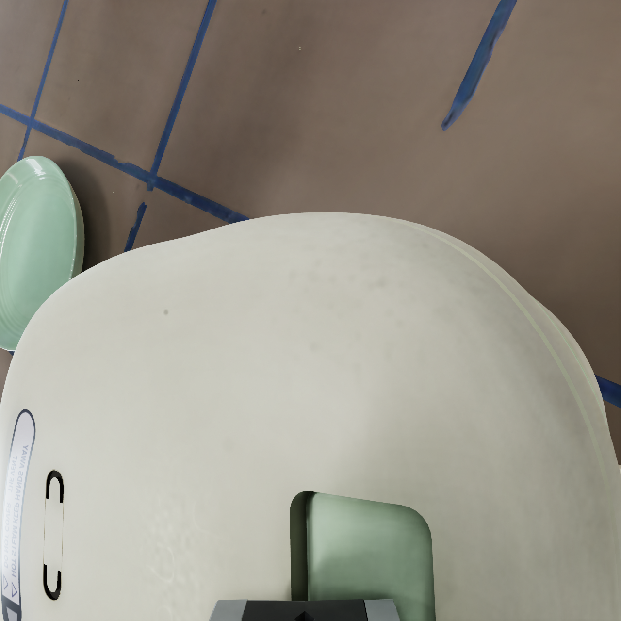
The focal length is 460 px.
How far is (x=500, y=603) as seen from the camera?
0.216ft

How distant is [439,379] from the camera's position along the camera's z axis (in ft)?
0.239

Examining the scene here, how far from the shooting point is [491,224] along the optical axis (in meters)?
0.251

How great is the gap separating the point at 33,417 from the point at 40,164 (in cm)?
42.5

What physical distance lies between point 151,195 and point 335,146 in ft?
0.609

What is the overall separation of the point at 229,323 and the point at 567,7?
0.867 feet

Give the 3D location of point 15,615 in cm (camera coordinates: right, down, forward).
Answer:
(-8.6, 8.9, 13.2)

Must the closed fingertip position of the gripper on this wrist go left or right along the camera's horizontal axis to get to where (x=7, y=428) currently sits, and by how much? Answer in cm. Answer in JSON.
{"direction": "left", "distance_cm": 9.5}

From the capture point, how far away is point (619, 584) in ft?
0.232

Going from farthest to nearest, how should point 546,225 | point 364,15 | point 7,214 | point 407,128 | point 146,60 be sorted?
point 7,214
point 146,60
point 364,15
point 407,128
point 546,225

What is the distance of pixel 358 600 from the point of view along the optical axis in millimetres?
73

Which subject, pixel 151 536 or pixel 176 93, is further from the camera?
pixel 176 93

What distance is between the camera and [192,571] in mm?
95

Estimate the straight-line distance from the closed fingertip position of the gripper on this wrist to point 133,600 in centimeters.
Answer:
5.0

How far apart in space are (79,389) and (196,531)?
0.053 metres

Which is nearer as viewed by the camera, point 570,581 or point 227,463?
point 570,581

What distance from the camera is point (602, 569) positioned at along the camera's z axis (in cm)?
6.8

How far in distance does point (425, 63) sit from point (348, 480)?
27.7cm

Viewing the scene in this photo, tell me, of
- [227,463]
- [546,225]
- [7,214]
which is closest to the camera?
[227,463]

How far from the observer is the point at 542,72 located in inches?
9.58

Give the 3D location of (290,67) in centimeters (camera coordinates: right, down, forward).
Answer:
(-1.4, -17.7, 33.3)

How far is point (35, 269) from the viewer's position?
48.0 cm

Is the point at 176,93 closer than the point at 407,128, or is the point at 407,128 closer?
the point at 407,128

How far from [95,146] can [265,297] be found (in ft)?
1.469

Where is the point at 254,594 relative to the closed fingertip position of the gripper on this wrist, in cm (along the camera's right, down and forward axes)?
(-1.0, -0.2, 0.9)

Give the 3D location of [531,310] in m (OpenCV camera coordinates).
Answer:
(0.040, 0.000, 0.083)
